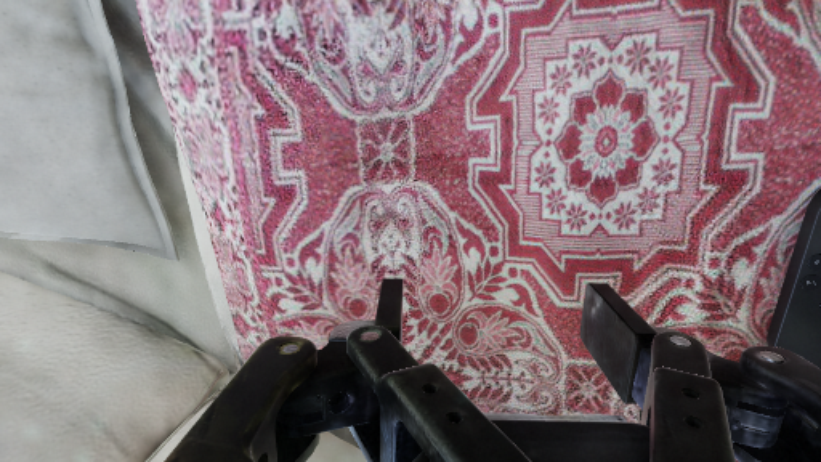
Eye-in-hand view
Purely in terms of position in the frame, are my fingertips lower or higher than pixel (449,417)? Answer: Higher
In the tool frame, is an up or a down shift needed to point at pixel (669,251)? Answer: Down
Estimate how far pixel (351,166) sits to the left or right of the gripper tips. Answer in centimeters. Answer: 6.2 centimeters to the left
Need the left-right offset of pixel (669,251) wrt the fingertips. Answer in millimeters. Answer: 120 millimeters to the right
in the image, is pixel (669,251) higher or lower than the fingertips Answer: Higher
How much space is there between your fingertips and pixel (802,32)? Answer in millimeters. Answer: About 207 millimeters
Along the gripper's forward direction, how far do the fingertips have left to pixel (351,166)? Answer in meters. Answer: About 0.128 meters
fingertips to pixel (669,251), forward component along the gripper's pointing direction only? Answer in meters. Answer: About 0.100 meters
